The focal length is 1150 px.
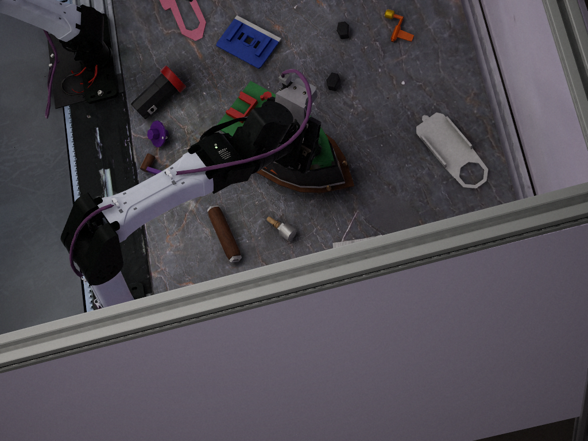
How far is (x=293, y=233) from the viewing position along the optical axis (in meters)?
2.17

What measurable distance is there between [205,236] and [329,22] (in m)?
0.51

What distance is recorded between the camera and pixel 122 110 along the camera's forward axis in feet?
7.70

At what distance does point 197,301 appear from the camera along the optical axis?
111.1cm

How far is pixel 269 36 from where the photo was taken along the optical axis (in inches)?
91.78

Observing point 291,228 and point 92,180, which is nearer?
point 291,228

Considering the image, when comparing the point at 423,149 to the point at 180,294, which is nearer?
the point at 180,294

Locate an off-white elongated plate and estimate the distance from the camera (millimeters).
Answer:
(452, 141), 2181 millimeters

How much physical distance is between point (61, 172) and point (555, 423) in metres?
1.29

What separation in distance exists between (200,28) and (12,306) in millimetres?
681

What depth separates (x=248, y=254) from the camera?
2.19 m

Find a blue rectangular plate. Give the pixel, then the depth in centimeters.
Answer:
(239, 27), 234.5 centimeters

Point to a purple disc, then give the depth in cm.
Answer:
[154,133], 227.7 cm

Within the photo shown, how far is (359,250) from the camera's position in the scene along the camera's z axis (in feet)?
3.56

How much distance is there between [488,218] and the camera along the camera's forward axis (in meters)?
1.07

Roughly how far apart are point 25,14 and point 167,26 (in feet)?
1.07

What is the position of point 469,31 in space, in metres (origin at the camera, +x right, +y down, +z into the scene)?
(0.344, -0.370, 2.259)

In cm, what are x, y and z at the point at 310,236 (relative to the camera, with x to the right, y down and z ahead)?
(3.1, 3.1, 217.4)

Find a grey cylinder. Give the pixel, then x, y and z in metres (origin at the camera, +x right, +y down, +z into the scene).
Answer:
(290, 233), at (-0.007, 0.024, 2.157)

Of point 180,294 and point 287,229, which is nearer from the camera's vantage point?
point 180,294

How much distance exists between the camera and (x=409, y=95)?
7.336 feet
